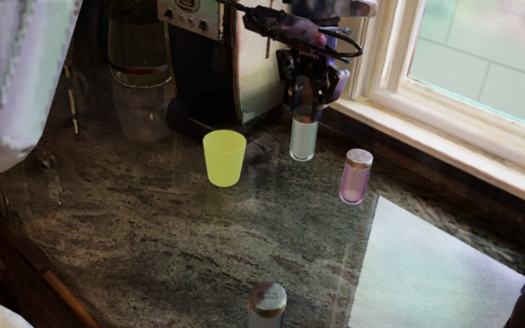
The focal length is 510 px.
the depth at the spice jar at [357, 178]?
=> Approx. 86.8 cm
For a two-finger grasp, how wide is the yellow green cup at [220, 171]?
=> Approx. 6.7 cm
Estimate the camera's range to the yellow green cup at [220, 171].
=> Approx. 88.8 cm
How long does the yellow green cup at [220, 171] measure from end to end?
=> Approx. 10.2 cm
